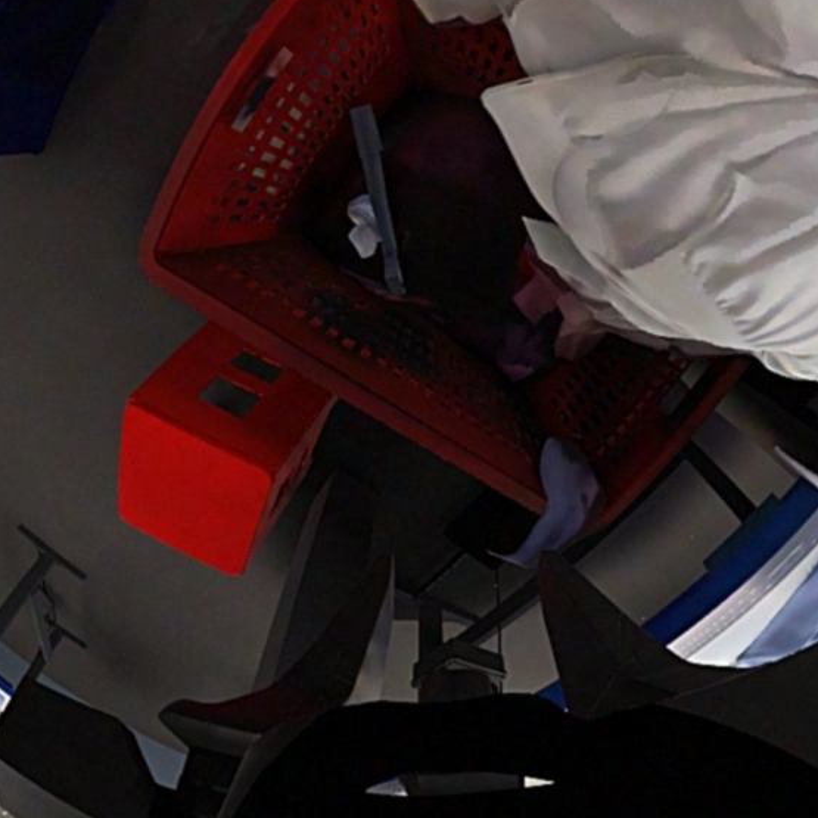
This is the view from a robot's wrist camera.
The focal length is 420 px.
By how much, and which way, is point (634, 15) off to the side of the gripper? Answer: 0.087 m right, roughly.
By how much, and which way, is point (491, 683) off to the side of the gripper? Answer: 0.050 m right, roughly.
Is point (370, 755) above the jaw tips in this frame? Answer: No.
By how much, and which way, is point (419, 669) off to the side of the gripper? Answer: 0.015 m left, roughly.
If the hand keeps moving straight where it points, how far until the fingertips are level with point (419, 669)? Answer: Looks like 0.113 m.
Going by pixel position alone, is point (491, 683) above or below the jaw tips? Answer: Point (491, 683) appears below the jaw tips in the camera image.
